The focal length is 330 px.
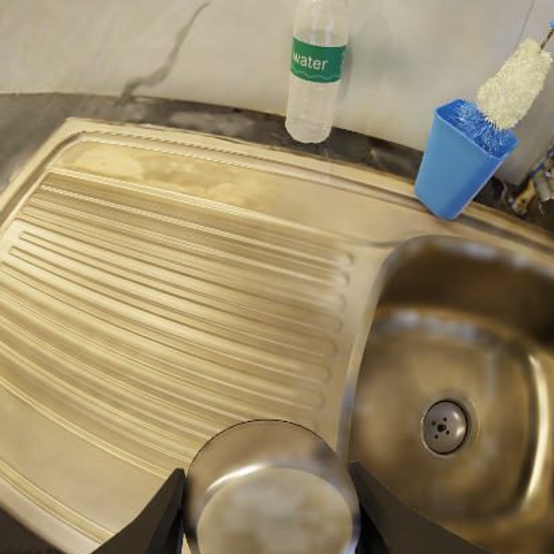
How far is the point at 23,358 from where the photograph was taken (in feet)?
0.783

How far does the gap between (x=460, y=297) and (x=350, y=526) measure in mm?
427

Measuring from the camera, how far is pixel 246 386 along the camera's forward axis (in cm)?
25.4

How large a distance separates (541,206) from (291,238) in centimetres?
30.4

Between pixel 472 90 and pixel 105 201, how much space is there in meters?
0.457

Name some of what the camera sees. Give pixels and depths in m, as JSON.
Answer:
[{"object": "cleaning brush", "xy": [510, 88], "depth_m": 0.197}, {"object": "small silver tapered cylinder", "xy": [303, 512], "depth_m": 0.074}, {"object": "clear water bottle", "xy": [316, 106], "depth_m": 0.334}]

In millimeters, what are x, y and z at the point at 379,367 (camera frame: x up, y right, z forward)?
(-129, 146, 442)

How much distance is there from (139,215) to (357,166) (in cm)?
25.7

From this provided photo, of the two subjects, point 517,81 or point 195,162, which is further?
point 195,162

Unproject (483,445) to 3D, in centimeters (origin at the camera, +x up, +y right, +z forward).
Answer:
(-25.8, 31.3, 39.0)

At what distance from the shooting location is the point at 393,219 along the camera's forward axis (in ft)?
1.138

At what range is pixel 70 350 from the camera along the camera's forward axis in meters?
0.251

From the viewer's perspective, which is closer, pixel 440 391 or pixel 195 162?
pixel 195 162

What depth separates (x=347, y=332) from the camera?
0.285 m

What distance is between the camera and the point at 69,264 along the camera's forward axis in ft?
0.955

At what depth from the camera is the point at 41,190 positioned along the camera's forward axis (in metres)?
0.338

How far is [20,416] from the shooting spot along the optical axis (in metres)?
0.211

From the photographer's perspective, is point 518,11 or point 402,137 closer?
point 518,11
